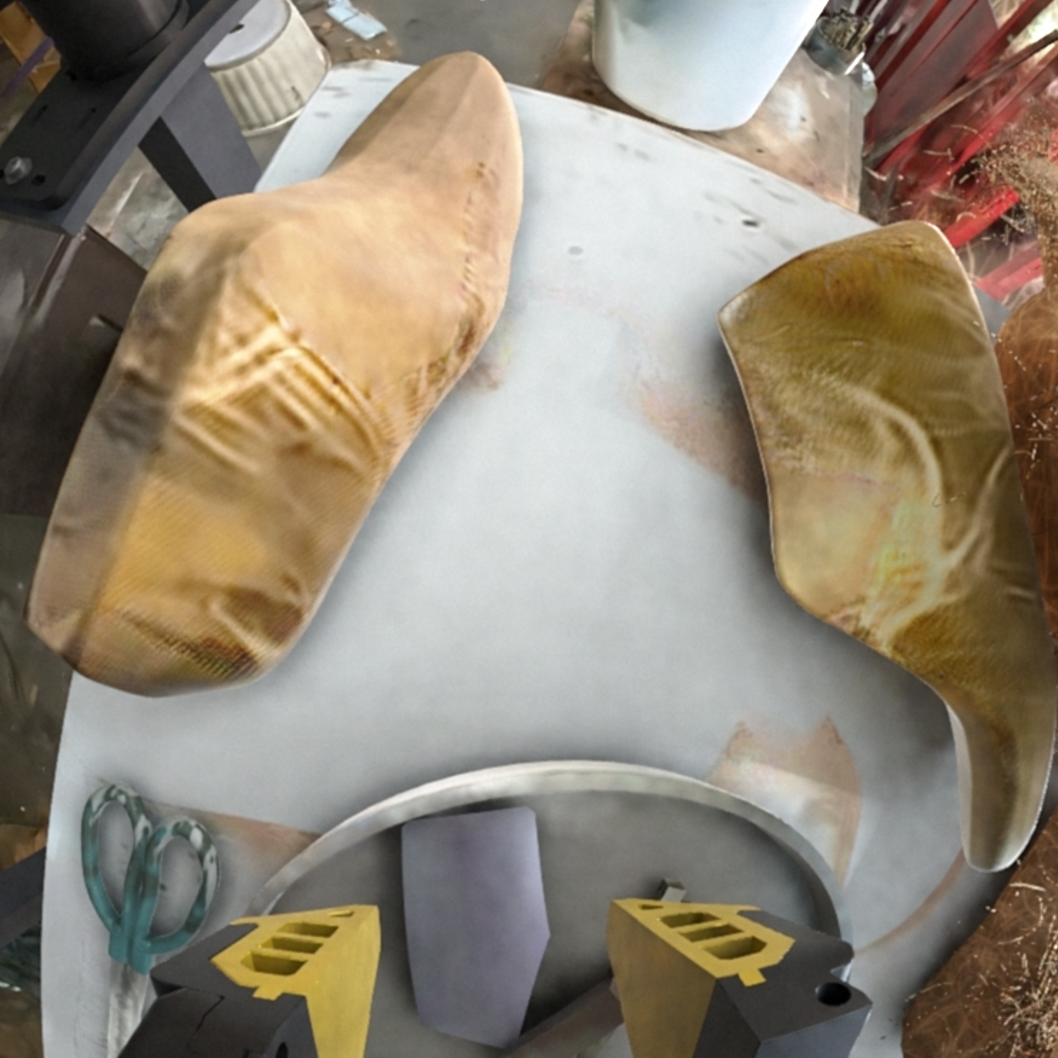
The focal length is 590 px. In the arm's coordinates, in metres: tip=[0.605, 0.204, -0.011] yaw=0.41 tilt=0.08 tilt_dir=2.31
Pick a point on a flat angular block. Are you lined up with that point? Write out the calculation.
Flat angular block: at (452, 931)
Where the gripper would land: (491, 857)
Error right in the image ≈ -0.012 m
Error up in the image ≈ -0.028 m
Image right, in the arm's axes = (cos(yaw), sin(yaw)) = (cos(0.41), sin(0.41)) = (0.917, 0.399)
Image up, in the arm's axes = (-sin(yaw), cos(yaw)) = (-0.399, 0.917)
Move = error right * image right + error up * image up = -0.012 * (0.917, 0.399) + (-0.028) * (-0.399, 0.917) = (0.000, -0.030) m
Target = tip + move = (0.605, 0.204) + (0.000, -0.030) = (0.605, 0.174) m
Distance to move = sqrt(0.000^2 + (-0.030)^2) = 0.030 m
Lined up (within 0.02 m)? 0.030 >= 0.02, so no
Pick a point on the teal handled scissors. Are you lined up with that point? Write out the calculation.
Teal handled scissors: at (138, 912)
Where the gripper would land: (491, 857)
Error right in the image ≈ -0.135 m
Error up in the image ≈ -0.048 m
Image right, in the arm's axes = (cos(yaw), sin(yaw)) = (cos(0.41), sin(0.41)) = (0.917, 0.399)
Image up, in the arm's axes = (-sin(yaw), cos(yaw)) = (-0.399, 0.917)
Move = error right * image right + error up * image up = -0.135 * (0.917, 0.399) + (-0.048) * (-0.399, 0.917) = (-0.105, -0.098) m
Target = tip + move = (0.605, 0.204) + (-0.105, -0.098) = (0.500, 0.106) m
Distance to move = sqrt((-0.105)^2 + (-0.098)^2) = 0.144 m
Lined up (within 0.02 m)? 0.144 >= 0.02, so no
